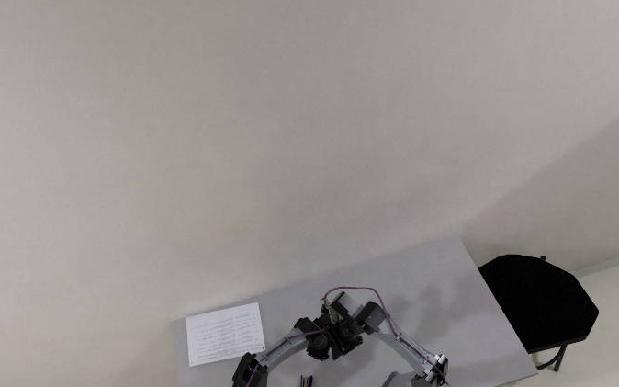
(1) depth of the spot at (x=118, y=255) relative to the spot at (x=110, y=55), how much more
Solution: The spot at (x=118, y=255) is 0.54 m farther back.
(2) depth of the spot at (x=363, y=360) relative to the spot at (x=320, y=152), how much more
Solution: The spot at (x=363, y=360) is 0.29 m farther back.
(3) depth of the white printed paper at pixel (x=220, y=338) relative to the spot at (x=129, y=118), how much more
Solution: The white printed paper at pixel (x=220, y=338) is 0.71 m farther back.
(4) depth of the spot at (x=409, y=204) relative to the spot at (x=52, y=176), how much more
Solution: The spot at (x=409, y=204) is 0.61 m farther back.
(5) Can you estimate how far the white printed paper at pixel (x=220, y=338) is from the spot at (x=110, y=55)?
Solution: Looks like 1.24 m.
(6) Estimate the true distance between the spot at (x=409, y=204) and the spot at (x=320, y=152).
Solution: About 0.51 m, straight-line.
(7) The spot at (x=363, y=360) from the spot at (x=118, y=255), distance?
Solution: Best guess: 0.94 m.
